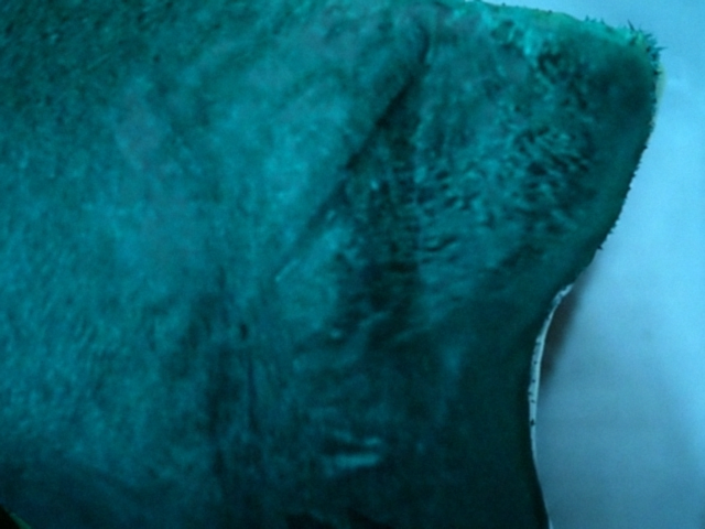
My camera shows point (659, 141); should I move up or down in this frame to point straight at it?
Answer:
Up.
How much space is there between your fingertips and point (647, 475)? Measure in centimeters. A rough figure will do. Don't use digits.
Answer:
Four centimetres.
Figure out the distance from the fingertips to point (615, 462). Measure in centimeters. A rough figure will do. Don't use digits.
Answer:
Three centimetres.
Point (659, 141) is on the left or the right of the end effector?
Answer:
Right.
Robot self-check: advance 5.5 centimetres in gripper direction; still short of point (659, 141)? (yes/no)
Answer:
No.
